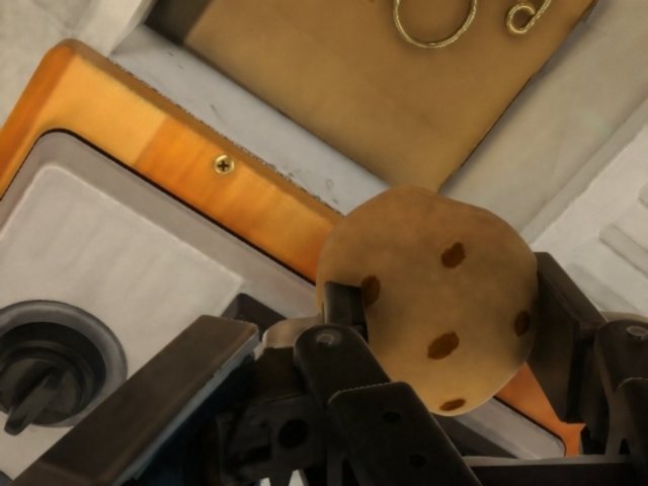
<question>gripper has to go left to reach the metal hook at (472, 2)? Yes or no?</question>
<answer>No.</answer>
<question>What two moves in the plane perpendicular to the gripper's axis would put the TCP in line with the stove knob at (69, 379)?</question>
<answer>Left 4.1 inches, down 2.1 inches.</answer>
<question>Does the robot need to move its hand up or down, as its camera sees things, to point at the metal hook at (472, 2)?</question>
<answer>Up.</answer>
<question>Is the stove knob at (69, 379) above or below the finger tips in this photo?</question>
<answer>Below.</answer>
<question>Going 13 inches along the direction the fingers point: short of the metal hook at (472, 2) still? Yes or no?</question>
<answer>No.</answer>
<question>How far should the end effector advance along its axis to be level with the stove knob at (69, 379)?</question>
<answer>Approximately 1.9 inches.</answer>
